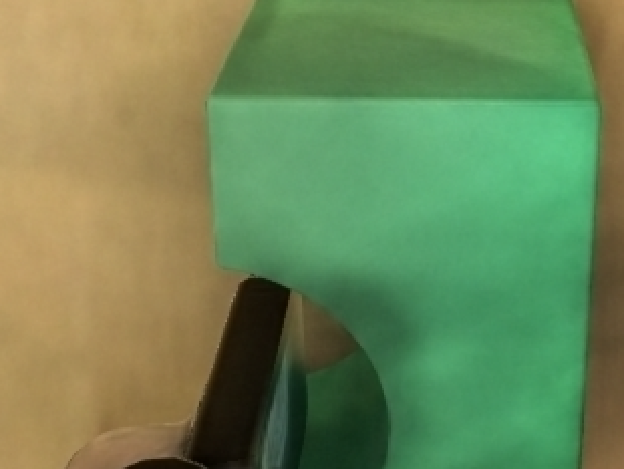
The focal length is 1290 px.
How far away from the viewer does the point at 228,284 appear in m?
0.175

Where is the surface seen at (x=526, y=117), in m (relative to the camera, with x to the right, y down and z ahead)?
(0.020, -0.011, 0.119)

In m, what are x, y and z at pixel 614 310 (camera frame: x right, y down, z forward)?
(0.040, 0.010, 0.170)

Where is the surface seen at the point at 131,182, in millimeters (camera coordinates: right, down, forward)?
(-23, -7, 169)

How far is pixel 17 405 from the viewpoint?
18.8 centimetres

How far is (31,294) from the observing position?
0.587 feet

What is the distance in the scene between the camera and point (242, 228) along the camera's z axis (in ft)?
0.420

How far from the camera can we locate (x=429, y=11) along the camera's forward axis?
0.143 metres

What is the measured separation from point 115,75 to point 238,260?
43mm

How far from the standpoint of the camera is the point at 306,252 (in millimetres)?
128

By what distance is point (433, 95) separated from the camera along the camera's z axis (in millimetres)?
121

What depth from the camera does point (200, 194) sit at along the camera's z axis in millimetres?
169

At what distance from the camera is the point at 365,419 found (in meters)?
0.158

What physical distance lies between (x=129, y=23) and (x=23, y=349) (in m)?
0.051
